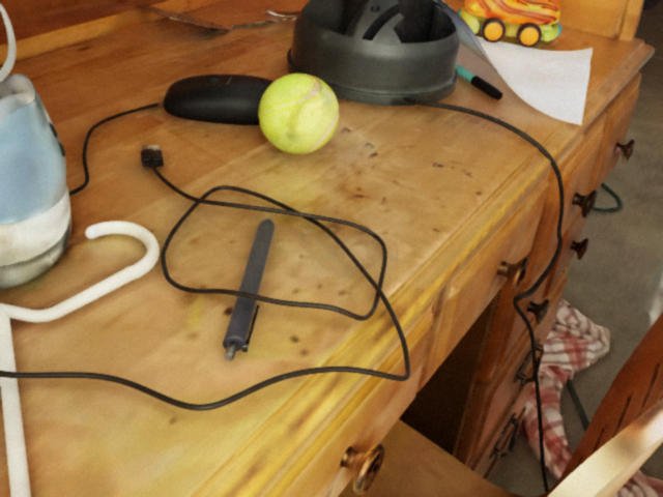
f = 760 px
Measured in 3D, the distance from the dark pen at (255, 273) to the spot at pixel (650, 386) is 304 mm.
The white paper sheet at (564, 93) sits 784 mm from the camera.
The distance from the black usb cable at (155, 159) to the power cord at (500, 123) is 304 mm.
